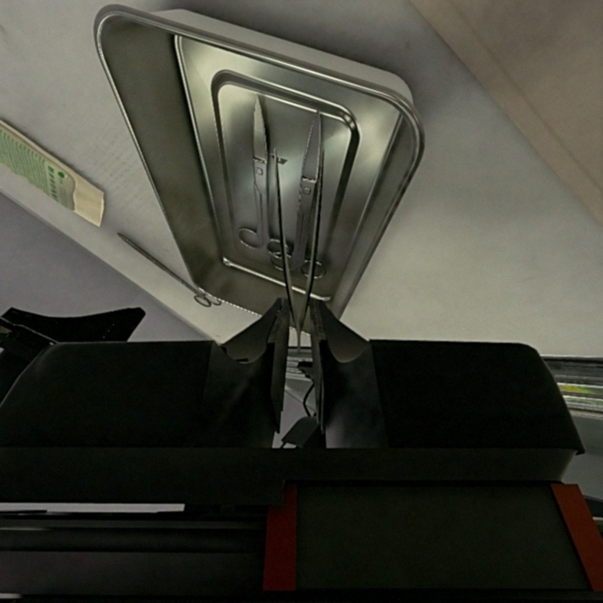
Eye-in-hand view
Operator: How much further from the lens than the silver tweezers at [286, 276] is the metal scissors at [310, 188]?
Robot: 3.1 inches.
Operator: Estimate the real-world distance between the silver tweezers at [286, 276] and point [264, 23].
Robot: 5.0 inches.
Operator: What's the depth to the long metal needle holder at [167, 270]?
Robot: 15.9 inches.
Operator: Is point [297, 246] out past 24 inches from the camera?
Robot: No.
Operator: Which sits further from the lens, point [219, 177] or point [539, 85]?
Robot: Point [219, 177].
